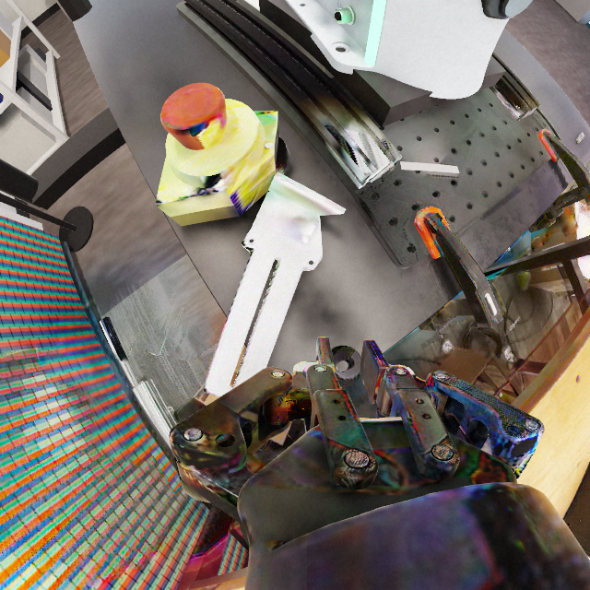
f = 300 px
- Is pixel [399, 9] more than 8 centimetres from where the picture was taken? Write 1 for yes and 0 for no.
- 1
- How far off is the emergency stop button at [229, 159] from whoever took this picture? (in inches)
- 6.7 inches
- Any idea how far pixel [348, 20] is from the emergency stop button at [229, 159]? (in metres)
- 0.150 metres
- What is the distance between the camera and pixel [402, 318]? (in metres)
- 0.230 metres
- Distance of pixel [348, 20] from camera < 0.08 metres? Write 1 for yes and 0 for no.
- 0
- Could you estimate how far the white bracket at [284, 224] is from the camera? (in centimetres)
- 23.0 centimetres
